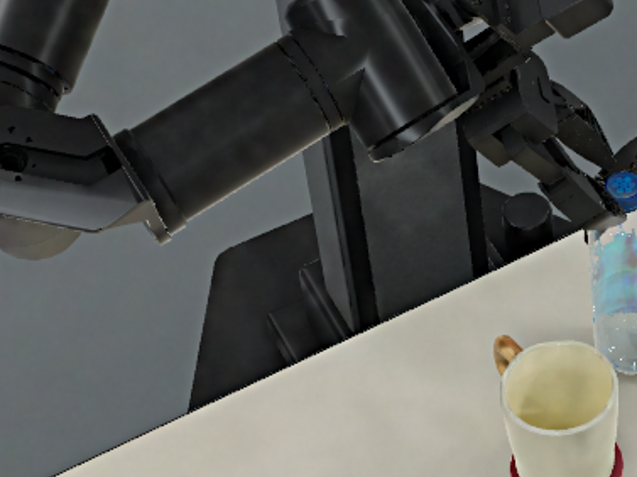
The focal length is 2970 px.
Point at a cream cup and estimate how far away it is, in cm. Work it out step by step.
Position in the image: (551, 445)
Edge pixels: (503, 418), (616, 418)
Size in the image = 616 − 503 = 113 px
Real size ≈ 8.9 cm
Depth = focal length × real size / size in the image = 2970 × 8.9 / 113 = 233.9 cm
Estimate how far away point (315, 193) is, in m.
2.860
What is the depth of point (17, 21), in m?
2.050
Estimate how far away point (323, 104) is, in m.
2.041
